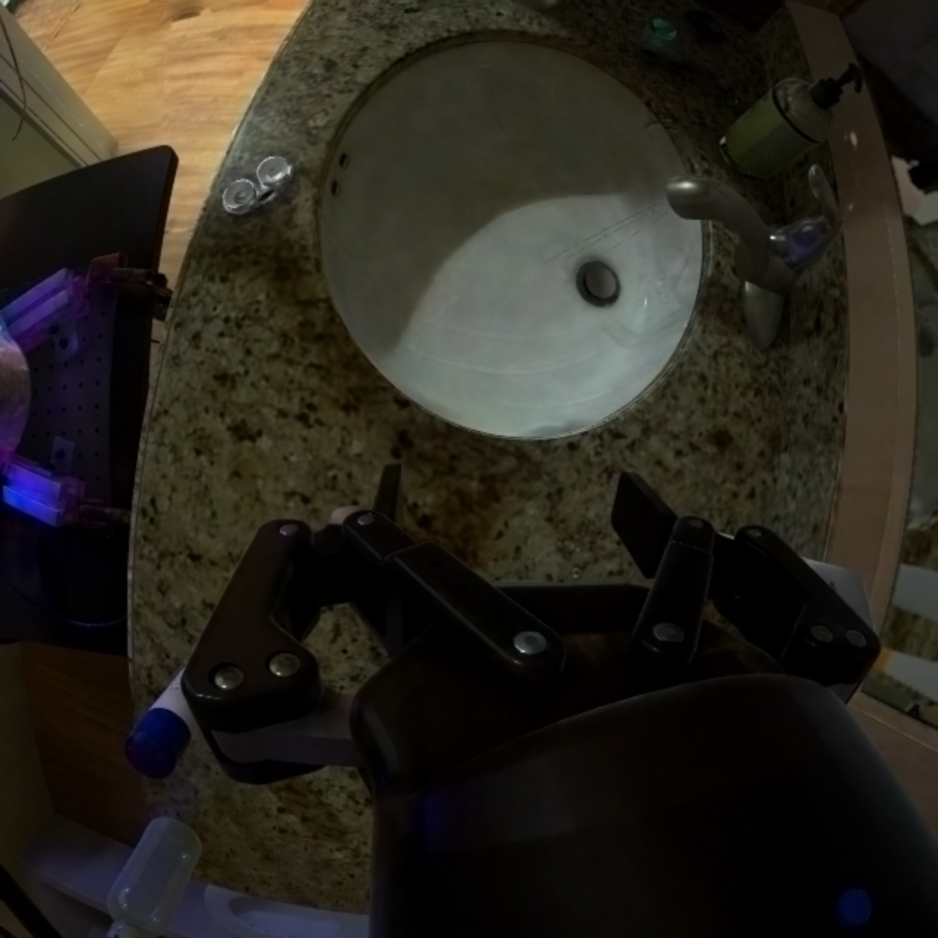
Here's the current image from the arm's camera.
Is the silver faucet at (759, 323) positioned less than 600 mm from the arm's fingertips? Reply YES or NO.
YES
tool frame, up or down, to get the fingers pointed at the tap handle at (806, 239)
up
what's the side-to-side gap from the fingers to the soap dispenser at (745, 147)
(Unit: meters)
0.272 m to the right
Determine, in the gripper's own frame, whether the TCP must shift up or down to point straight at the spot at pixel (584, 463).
down
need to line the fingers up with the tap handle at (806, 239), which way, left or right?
right
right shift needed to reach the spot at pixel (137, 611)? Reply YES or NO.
NO
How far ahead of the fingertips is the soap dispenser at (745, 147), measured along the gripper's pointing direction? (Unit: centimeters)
25.4 cm
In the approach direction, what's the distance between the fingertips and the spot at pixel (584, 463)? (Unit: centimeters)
16.7 cm
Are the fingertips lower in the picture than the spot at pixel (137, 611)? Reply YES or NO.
NO
